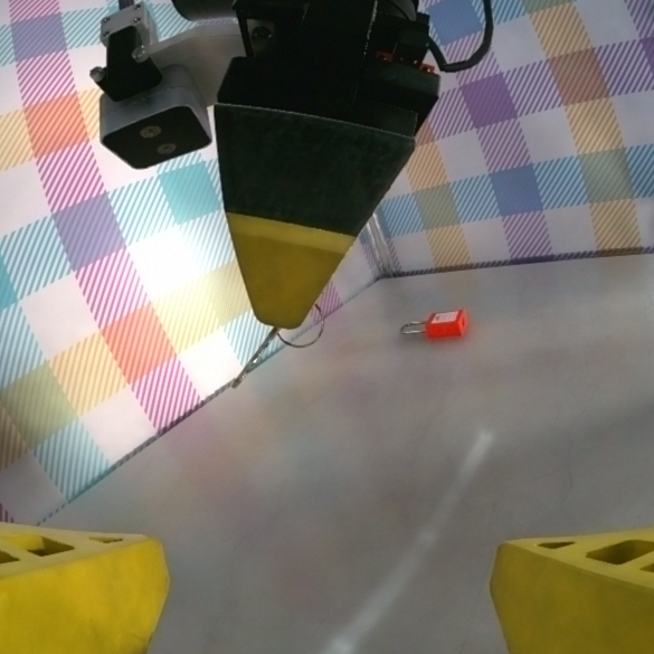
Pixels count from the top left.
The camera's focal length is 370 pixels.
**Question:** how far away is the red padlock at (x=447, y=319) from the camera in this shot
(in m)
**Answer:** 0.439 m.

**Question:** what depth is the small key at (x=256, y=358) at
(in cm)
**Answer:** 13.0 cm.

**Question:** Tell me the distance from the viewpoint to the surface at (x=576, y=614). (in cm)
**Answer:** 3.1 cm.

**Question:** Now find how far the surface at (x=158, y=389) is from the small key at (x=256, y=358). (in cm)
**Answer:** 43.9 cm.

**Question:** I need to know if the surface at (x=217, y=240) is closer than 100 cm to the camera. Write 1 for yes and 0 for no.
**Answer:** 1

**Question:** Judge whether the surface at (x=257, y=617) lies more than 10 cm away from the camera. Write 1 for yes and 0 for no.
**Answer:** 1

